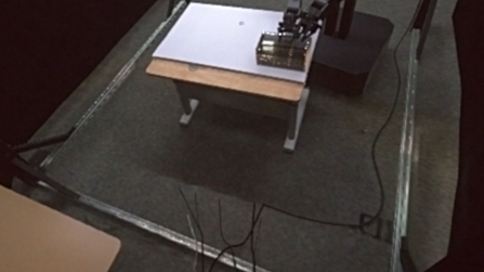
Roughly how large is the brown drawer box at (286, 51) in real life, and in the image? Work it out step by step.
Actual size ≈ 24.4 cm
Edges: (256, 47), (310, 55)
Apparent size = √((310 - 256)² + (55 - 47)²) = 55 px
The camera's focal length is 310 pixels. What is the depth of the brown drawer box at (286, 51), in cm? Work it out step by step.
Distance = focal length · actual size / apparent size = 310 · 24.4 / 55 = 137.5 cm
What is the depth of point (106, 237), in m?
0.902
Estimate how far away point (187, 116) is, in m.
2.082
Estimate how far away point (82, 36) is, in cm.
219.4
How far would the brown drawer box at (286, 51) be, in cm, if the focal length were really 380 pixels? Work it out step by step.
Distance = focal length · actual size / apparent size = 380 · 24.4 / 55 = 168.6 cm
